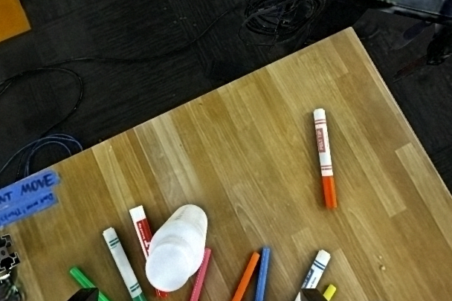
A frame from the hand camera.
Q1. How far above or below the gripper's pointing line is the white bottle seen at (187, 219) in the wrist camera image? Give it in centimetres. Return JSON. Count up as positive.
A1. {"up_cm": 1.0}

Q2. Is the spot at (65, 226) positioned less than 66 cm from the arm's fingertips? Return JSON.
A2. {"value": true}

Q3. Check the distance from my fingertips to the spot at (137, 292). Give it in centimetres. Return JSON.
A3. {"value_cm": 27.6}

